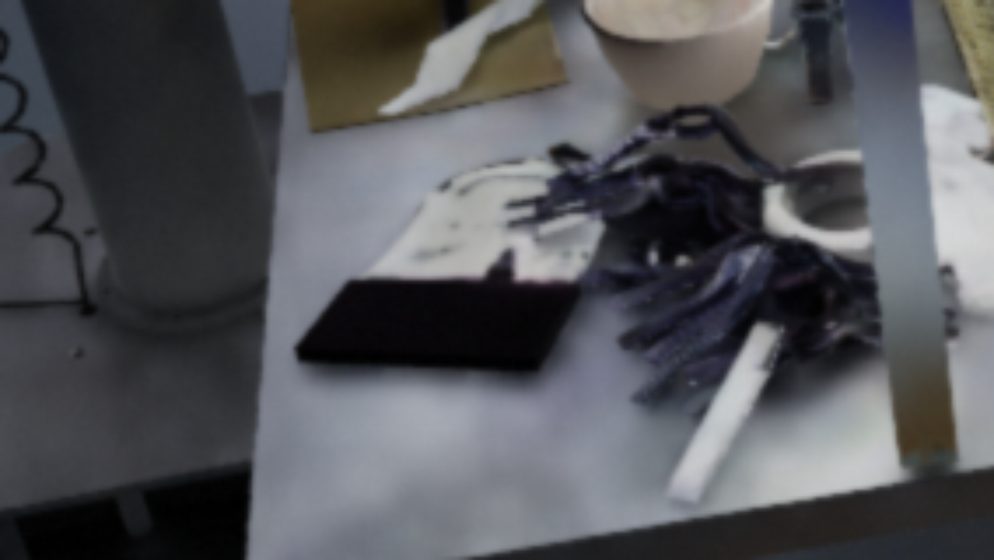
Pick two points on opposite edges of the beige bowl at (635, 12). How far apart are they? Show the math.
True span ≈ 13.2 cm
Opposite edges: (588, 26), (769, 26)
Apparent span = 769 − 588 = 181 px
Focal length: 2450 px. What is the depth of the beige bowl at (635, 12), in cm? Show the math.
Depth = focal length × true span ÷ apparent span = 2450 × 13.2 ÷ 181 = 178.7 cm
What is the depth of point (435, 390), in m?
1.572
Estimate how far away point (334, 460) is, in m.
1.526
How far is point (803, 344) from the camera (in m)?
1.555
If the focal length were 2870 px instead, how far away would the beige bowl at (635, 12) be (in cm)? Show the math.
Depth = focal length × true span ÷ apparent span = 2870 × 13.2 ÷ 181 = 209.3 cm
